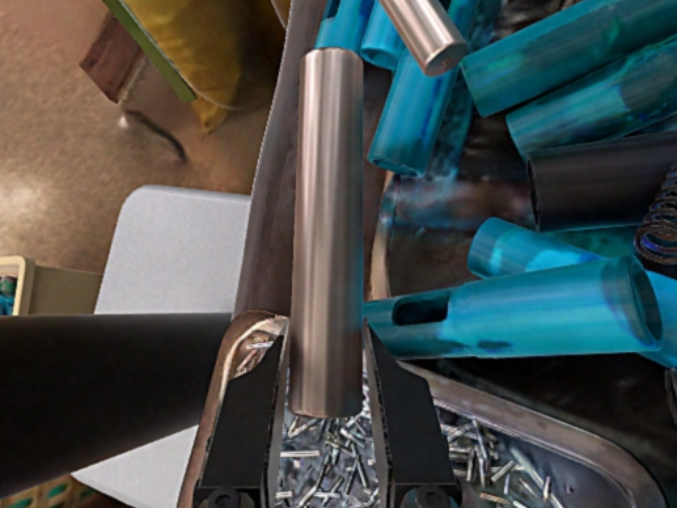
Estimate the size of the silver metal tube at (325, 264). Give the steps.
Real size ≈ 10.9 cm
Endpoints: (325, 47), (325, 418)
Size in pixels = 418 - 47 = 371 px
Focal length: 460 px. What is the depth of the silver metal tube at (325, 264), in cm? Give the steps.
Depth = focal length · real size / size in pixels = 460 · 10.9 / 371 = 13.5 cm
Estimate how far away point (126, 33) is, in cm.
118.6
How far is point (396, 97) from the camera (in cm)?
22.3
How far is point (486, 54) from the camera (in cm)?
20.3
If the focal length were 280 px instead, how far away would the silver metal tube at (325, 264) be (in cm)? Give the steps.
Depth = focal length · real size / size in pixels = 280 · 10.9 / 371 = 8.2 cm
